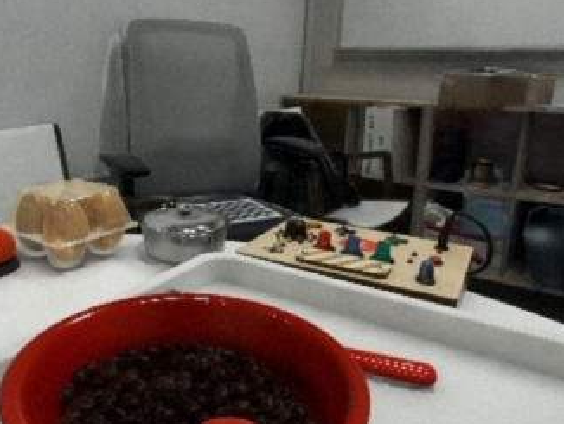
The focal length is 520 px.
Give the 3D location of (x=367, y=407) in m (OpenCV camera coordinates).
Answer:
(0.034, 0.080, 0.228)

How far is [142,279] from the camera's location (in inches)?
19.22

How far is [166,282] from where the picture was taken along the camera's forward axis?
0.42 meters

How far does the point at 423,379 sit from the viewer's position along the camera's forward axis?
344mm

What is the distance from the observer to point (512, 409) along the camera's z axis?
338mm

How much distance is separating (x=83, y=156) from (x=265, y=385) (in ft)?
4.69

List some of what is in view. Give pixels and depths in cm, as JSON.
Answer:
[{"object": "spoon", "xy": [372, 362], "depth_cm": 35.2}, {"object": "egg carton", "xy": [47, 217], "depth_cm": 47.6}]

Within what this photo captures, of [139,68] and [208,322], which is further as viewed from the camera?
[139,68]

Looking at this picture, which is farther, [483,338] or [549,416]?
[483,338]

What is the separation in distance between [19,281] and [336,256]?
29.2 cm

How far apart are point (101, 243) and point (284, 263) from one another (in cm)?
19.5

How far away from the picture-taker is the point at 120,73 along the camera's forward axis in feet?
5.37

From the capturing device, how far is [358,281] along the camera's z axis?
0.46 metres

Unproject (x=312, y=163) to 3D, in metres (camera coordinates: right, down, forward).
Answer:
(0.092, -0.167, 1.793)

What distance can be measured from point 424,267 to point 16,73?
4.135 feet

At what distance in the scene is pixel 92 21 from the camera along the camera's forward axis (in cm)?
150.0

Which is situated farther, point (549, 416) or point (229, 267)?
point (229, 267)

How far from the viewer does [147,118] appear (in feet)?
5.23
